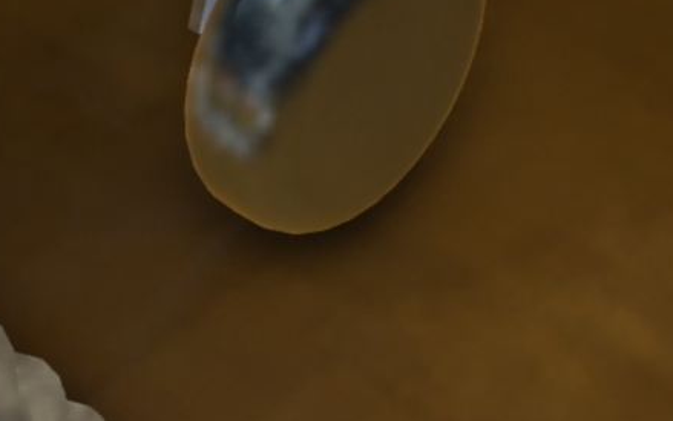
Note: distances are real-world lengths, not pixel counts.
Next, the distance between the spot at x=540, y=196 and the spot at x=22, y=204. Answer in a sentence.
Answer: The estimated distance from the spot at x=22, y=204 to the spot at x=540, y=196 is 7.1 cm.
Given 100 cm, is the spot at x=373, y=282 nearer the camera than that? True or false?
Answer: true
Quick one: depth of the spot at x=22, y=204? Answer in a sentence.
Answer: Seen from the camera, the spot at x=22, y=204 lies at a depth of 64.3 cm.
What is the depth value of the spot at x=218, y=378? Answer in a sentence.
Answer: Relative to the camera, the spot at x=218, y=378 sits at a depth of 61.9 cm.
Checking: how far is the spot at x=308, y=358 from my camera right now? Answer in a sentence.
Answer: In this image, the depth of the spot at x=308, y=358 is roughly 62.3 cm.
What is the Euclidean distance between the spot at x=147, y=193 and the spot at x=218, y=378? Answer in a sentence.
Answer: The 3D distance between the spot at x=147, y=193 and the spot at x=218, y=378 comes to 3.7 cm.
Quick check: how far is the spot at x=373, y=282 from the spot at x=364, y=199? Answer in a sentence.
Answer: A straight line from the spot at x=373, y=282 to the spot at x=364, y=199 would be 1.1 cm long.
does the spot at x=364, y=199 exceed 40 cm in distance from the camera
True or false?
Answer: true
